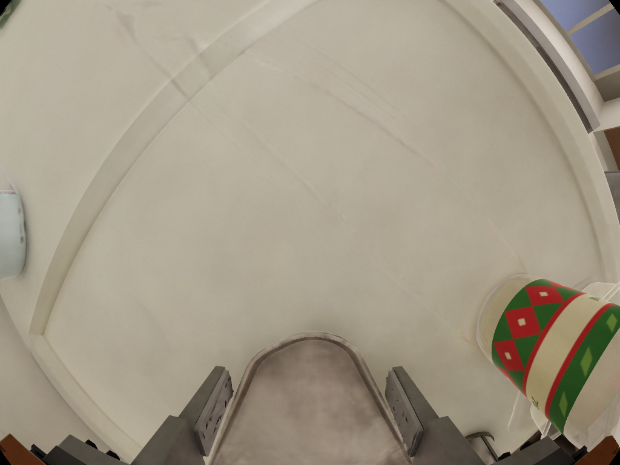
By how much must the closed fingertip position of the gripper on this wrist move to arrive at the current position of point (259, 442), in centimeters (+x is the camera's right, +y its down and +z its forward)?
(-2.5, 4.0, 0.1)

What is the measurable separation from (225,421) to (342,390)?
0.059 m

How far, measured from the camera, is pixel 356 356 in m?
0.095

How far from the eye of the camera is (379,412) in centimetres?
9.9

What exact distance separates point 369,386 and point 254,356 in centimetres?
5.1

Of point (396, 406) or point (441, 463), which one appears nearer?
point (441, 463)

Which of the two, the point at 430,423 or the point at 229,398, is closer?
the point at 430,423

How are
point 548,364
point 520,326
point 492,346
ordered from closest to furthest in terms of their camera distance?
point 548,364 < point 520,326 < point 492,346

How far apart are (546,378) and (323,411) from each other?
0.386ft

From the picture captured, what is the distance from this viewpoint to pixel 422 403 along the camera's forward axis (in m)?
0.072

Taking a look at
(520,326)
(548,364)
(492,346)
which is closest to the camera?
(548,364)

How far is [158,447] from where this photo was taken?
45 millimetres

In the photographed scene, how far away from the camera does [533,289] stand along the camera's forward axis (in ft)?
0.408

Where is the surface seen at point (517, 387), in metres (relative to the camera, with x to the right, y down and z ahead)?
(0.132, 0.098, 0.107)

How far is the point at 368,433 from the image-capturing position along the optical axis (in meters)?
0.099

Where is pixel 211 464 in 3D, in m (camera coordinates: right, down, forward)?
(-0.059, 0.137, 0.103)

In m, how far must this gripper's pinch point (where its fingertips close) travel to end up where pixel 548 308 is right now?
0.141

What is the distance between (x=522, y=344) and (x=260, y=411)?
0.149 meters

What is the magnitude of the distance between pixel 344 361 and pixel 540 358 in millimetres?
112

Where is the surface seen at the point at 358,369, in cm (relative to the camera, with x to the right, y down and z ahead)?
(2.0, 5.6, 9.6)

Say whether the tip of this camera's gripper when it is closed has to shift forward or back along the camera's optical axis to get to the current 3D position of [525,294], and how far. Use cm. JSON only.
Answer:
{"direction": "forward", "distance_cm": 2.9}

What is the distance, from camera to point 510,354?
4.54 inches

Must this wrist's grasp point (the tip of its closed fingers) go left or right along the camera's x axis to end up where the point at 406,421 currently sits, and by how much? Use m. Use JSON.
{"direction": "right", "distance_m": 0.034}

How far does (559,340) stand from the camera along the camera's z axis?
0.082 m

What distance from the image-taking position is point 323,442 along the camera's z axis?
0.317 feet

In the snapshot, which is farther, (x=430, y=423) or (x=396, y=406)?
(x=396, y=406)

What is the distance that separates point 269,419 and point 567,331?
0.156 metres
